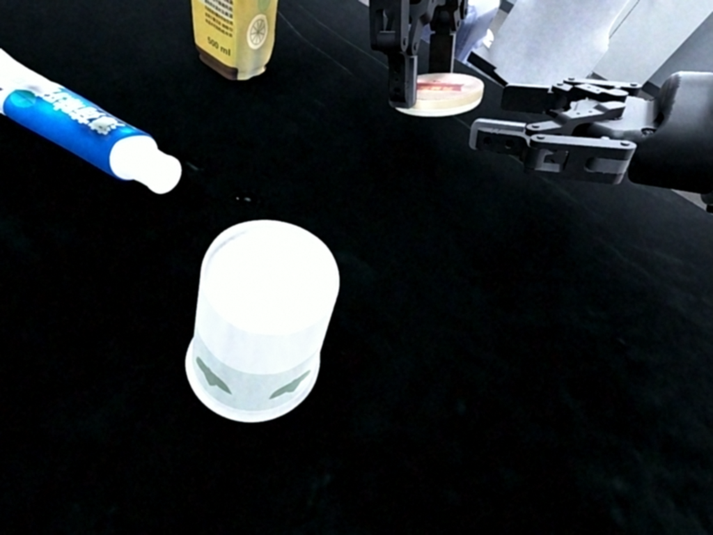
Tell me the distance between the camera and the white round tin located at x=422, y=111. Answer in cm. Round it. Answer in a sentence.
I'd estimate 30cm.

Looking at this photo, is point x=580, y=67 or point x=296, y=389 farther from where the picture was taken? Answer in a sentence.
Point x=580, y=67 is farther.

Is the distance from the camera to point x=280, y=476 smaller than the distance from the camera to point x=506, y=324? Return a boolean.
true

